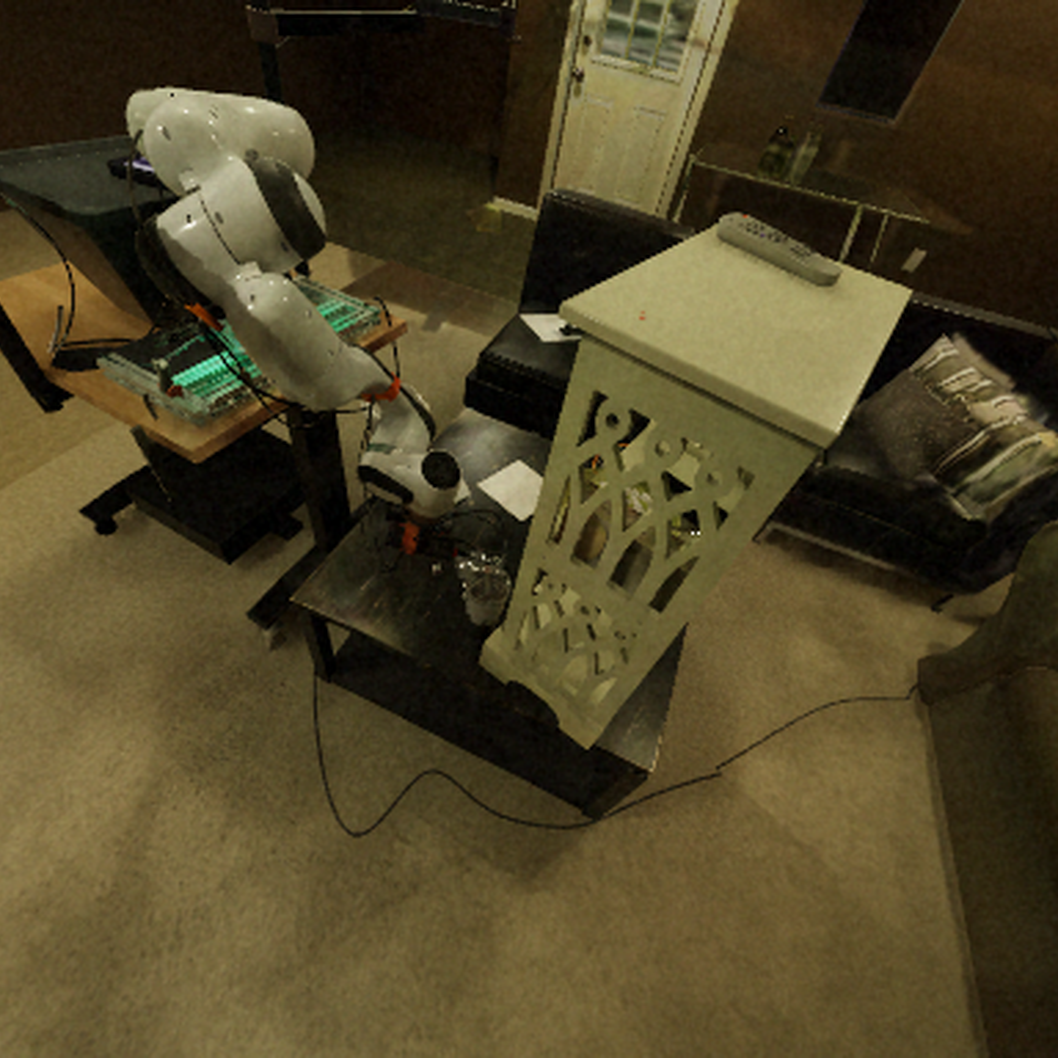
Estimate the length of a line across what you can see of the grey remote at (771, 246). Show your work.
Actual span ≈ 15.9 cm
Endpoints: (719, 220), (837, 279)
Span in pixels = sqrt((837 - 719)^2 + (279 - 220)^2) = 132 px
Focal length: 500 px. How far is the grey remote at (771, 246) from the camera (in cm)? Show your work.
Depth = focal length * actual span / span in pixels = 500 * 15.9 / 132 = 60.2 cm
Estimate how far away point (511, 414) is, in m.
1.933
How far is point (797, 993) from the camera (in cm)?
105.1
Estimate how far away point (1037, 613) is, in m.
1.262
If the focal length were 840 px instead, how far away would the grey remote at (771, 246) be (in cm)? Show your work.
Depth = focal length * actual span / span in pixels = 840 * 15.9 / 132 = 101.2 cm
